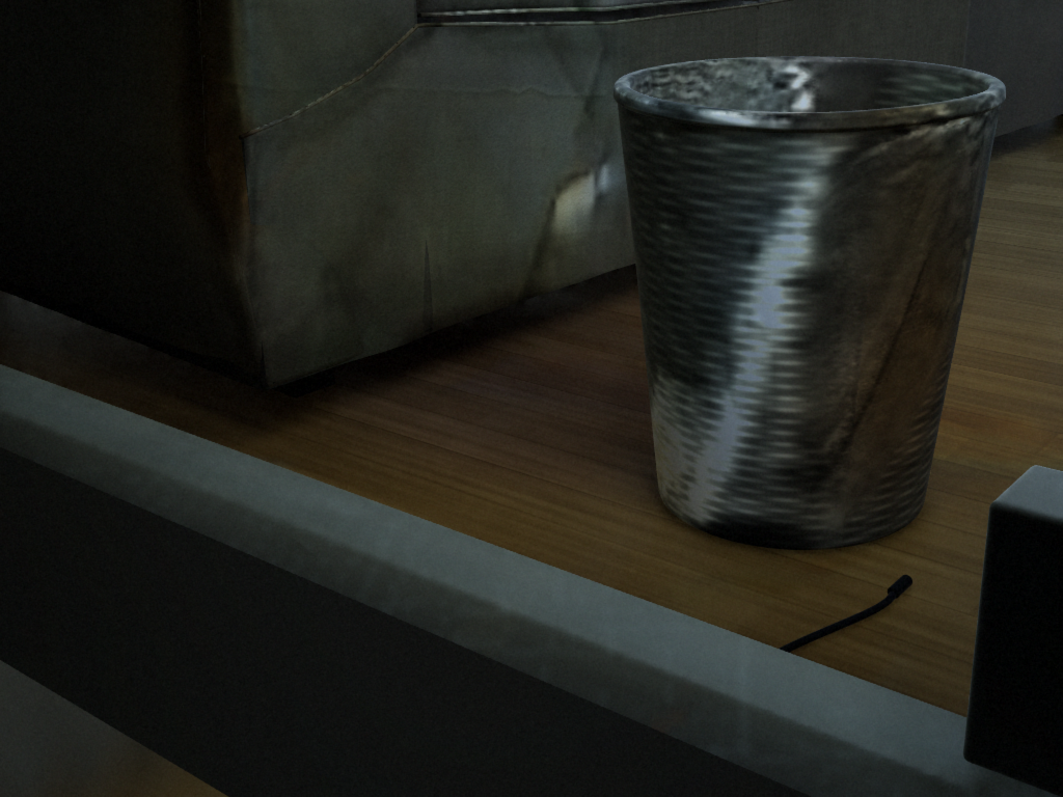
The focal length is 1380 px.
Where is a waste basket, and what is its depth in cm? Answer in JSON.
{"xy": [870, 242], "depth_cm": 92.1}
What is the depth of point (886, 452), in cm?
100.4
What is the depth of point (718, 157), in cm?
91.4
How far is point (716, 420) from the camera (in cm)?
100.4
